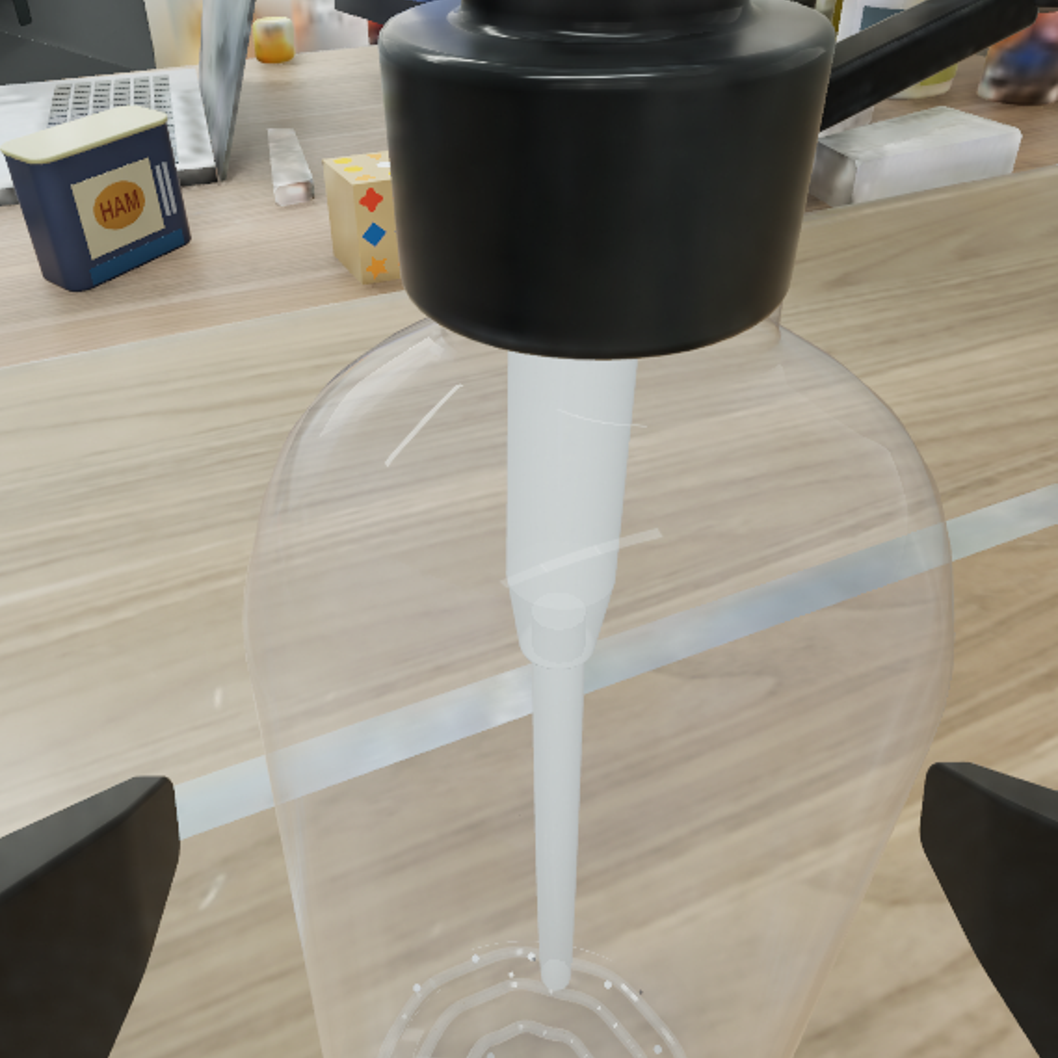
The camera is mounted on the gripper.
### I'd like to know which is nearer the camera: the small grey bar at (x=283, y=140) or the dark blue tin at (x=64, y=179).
The dark blue tin

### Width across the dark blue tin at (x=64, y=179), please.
9.8 centimeters

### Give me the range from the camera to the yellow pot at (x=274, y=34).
102.0 centimeters

